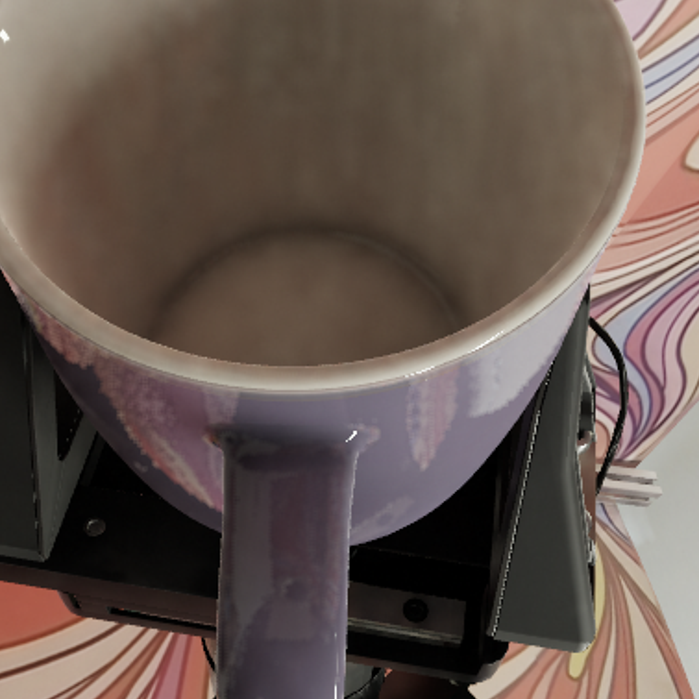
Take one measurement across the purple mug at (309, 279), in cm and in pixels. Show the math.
Physical size ~ 7.9 cm
Endpoints: (70, 394), (645, 119)
Size in pixels = sqrt((645 - 70)**2 + (394 - 119)**2) = 637 px
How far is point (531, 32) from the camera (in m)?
0.137
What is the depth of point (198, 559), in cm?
19.3
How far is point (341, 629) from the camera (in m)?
0.103
